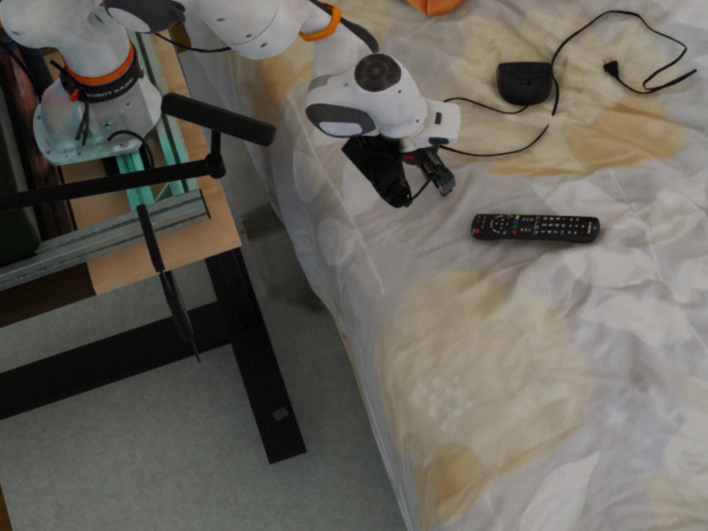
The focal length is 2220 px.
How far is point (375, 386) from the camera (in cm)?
363.4
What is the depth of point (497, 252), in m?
3.610
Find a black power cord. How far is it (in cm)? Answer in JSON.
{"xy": [611, 70], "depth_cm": 378.9}
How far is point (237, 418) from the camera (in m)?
4.278
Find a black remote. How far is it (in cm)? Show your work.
Position in the image: (518, 230)
Edge pixels: (471, 226), (599, 230)
Span in the image = sqrt((599 - 471)^2 + (230 - 226)^2) = 128 px
Real span ≈ 21.0 cm
Distance from the camera = focal length * real span / span in the image = 2220 * 21.0 / 128 = 364.2 cm
